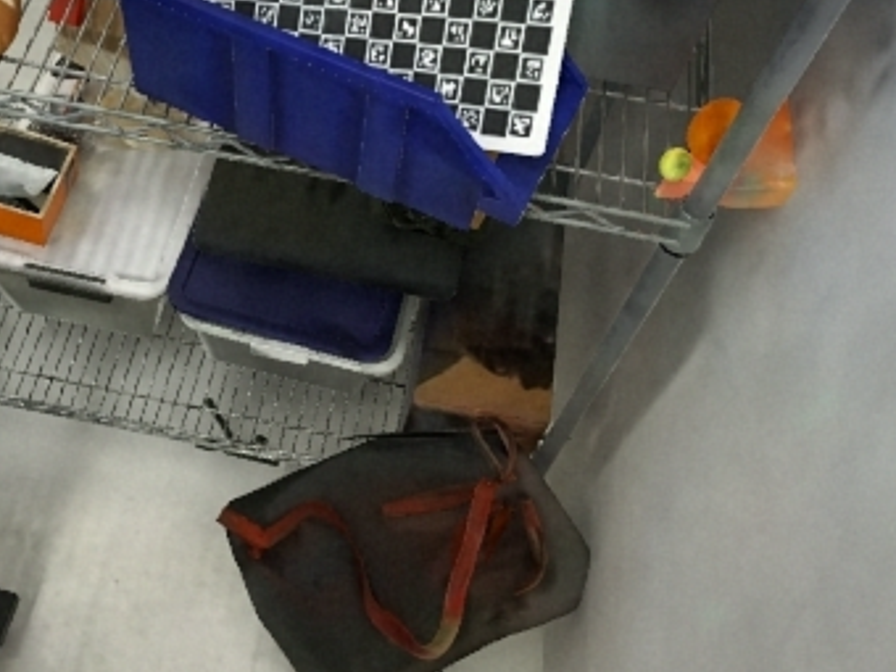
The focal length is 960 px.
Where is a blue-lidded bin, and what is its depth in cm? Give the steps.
Location: (296, 328)
Opposite edges: (171, 276), (402, 360)
Apparent span = sqrt((402 - 171)^2 + (360 - 276)^2) = 246 px
Real span ≈ 31.5 cm
Distance = focal length * real span / apparent span = 960 * 31.5 / 246 = 122.9 cm
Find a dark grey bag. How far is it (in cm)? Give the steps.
Location: (328, 578)
Opposite edges: (276, 645), (556, 498)
Apparent span = sqrt((556 - 276)^2 + (645 - 498)^2) = 316 px
Real span ≈ 41.2 cm
Distance = focal length * real span / apparent span = 960 * 41.2 / 316 = 125.2 cm
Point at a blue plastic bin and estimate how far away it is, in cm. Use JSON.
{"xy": [404, 148], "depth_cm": 72.3}
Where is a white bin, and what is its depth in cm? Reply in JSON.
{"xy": [143, 217], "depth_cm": 129.2}
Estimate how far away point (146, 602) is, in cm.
136.5
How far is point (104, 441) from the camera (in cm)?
147.8
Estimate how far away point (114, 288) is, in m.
1.227
